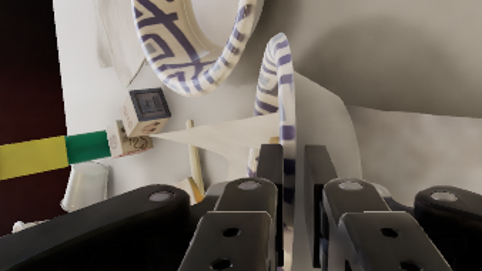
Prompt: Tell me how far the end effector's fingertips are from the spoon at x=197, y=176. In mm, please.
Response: 211 mm

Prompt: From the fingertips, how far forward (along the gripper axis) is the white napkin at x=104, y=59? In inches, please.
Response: 13.0 in

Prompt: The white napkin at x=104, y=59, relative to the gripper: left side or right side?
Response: Left

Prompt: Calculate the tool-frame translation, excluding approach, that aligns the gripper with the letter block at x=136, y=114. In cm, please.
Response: Left 12.0 cm, then down 2.4 cm

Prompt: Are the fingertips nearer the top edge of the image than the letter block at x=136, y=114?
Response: No

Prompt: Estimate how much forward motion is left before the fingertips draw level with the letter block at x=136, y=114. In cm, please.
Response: 21.3 cm

